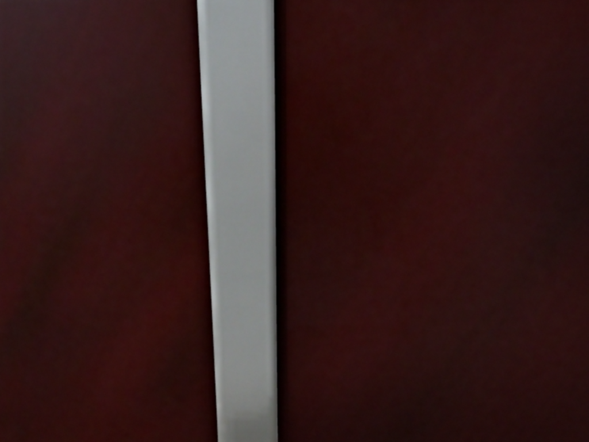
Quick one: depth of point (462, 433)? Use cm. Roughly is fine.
Estimated at 14 cm.

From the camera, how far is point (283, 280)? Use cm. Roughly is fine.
Roughly 12 cm from the viewpoint.

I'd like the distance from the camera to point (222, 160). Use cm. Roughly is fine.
Depth: 11 cm.

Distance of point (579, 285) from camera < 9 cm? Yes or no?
no

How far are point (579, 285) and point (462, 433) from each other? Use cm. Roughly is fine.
Best guess: 4 cm.

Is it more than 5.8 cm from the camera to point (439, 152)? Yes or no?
yes

